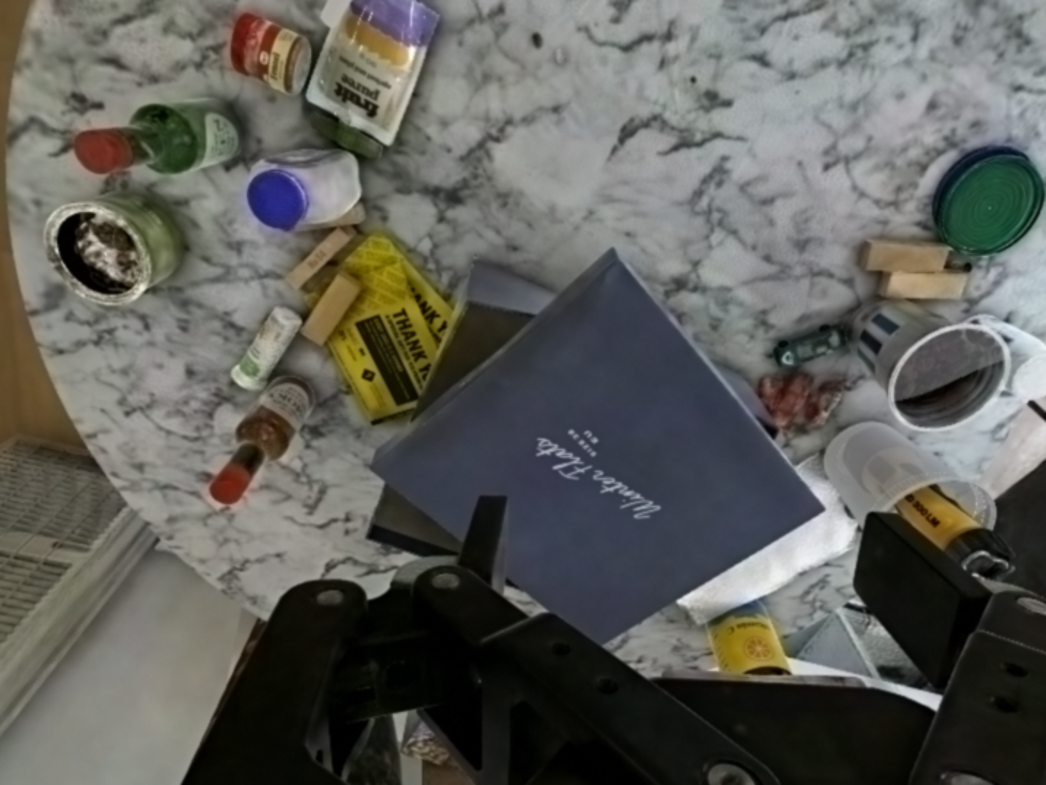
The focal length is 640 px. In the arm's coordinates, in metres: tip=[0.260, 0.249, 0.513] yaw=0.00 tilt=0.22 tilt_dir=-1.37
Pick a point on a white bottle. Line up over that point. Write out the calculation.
White bottle: at (335, 181)
Going straight down, the gripper lands at: (571, 193)
Error right in the picture ~ -0.188 m
Error up in the picture ~ 0.019 m
Picture right, in the arm's axes = (cos(yaw), sin(yaw)) = (cos(0.00), sin(0.00)) = (1.000, 0.000)
Picture up, in the arm's axes = (-sin(yaw), cos(yaw)) = (0.000, 1.000)
Move = error right * picture right + error up * picture up = -0.188 * (1.000, 0.000) + 0.019 * (0.000, 1.000) = (-0.188, 0.019) m
Target = tip + move = (0.260, 0.249) + (-0.188, 0.019) = (0.072, 0.268) m
Length of the move = sqrt((-0.188)**2 + 0.019**2) = 0.189 m
Lined up already (within 0.02 m)? 0.189 >= 0.02, so no
